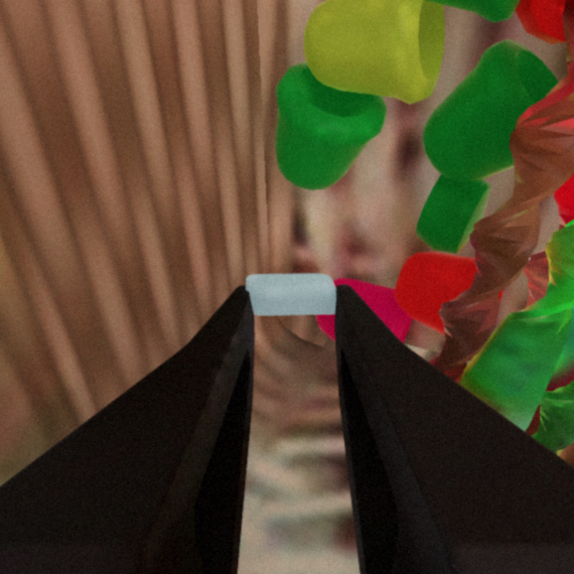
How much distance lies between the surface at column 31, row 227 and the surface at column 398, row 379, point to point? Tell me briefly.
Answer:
About 55 millimeters apart.
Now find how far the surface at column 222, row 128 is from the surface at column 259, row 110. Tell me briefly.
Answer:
It comes to 14 millimeters.
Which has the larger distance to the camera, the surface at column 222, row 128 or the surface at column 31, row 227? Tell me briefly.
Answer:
The surface at column 222, row 128 is farther.
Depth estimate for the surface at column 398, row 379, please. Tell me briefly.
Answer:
72 millimeters or so.
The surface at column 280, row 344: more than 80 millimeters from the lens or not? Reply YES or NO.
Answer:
YES
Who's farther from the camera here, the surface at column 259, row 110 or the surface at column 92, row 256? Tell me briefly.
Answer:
The farther one is the surface at column 259, row 110.
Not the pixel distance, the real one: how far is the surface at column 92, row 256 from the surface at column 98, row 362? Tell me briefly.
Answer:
The distance is about 21 millimeters.
